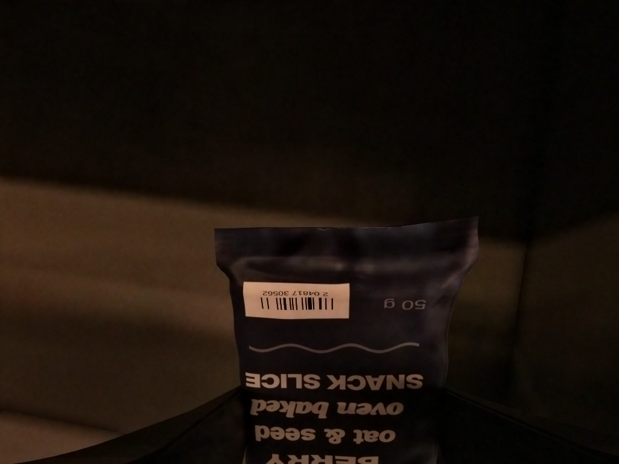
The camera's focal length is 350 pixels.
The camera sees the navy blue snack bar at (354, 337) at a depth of 9.3cm.
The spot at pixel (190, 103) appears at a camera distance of 23.0cm.
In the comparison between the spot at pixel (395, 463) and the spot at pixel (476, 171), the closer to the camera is the spot at pixel (395, 463).
